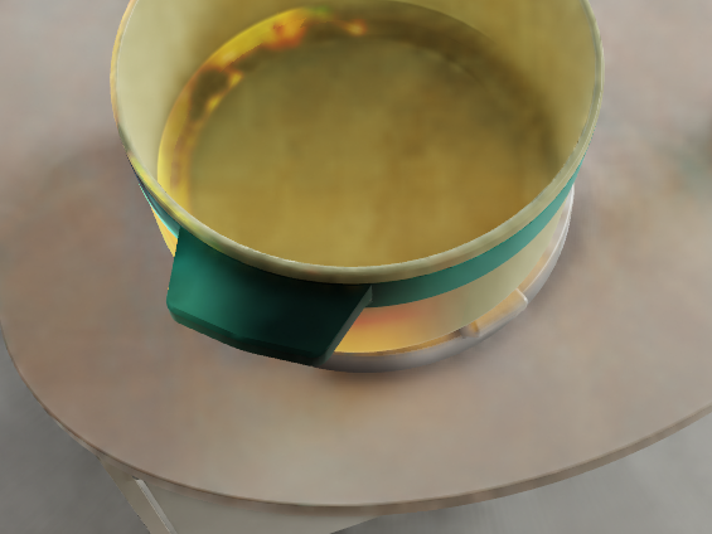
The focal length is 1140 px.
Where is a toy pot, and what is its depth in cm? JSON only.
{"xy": [350, 96], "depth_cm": 35.5}
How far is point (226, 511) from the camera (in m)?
0.591
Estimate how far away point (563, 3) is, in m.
0.303
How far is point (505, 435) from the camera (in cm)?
33.0
